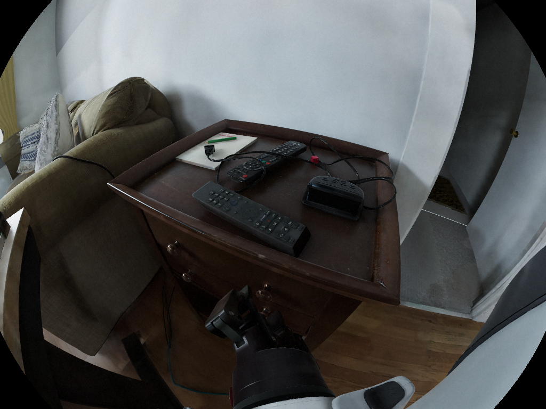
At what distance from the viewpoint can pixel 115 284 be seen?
2.010ft

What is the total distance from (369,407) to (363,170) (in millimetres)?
453

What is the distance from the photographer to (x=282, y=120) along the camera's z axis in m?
0.596

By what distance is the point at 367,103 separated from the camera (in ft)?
1.510

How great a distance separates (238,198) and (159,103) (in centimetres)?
66.1

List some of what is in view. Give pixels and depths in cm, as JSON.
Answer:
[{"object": "dark grey remote", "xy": [286, 229], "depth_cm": 26.4}, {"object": "fringed throw pillow", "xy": [52, 128], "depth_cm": 37.9}, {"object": "black remote", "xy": [252, 168], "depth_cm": 37.3}, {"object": "black cable", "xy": [359, 180], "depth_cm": 35.3}, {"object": "black electronic gadget", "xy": [333, 193], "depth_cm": 30.0}]

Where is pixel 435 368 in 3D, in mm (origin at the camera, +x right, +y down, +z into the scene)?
(731, 738, 513)

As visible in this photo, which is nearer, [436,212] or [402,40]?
[402,40]

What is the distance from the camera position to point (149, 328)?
2.236 ft

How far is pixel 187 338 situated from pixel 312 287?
738 millimetres

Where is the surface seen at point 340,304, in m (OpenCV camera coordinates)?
(0.092, 0.136, 0.250)

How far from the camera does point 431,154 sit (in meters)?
0.443

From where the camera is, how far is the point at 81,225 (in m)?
0.451

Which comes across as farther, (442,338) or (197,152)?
(442,338)

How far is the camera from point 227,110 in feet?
2.136

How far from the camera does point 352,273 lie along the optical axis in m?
0.234

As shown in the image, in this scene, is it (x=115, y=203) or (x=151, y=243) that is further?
(x=115, y=203)
